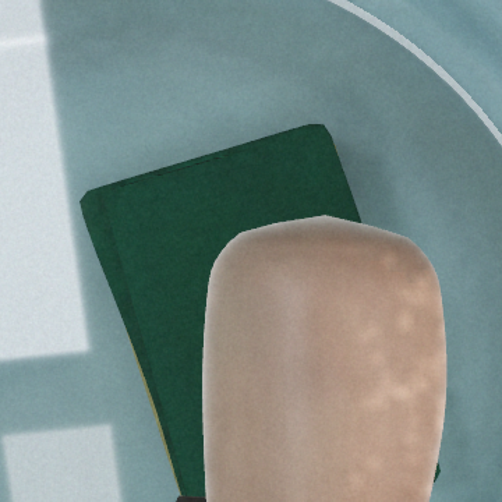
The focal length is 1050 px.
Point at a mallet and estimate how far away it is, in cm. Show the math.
Position in the image: (276, 346)
Edges: (203, 358), (445, 358)
Size in the image = 445 − 203 = 242 px
Actual size ≈ 3.0 cm
Depth = focal length × actual size ÷ size in the image = 1050 × 3.0 ÷ 242 = 13.0 cm
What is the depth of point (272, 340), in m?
0.122
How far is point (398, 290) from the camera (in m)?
0.124
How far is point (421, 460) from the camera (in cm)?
12.8
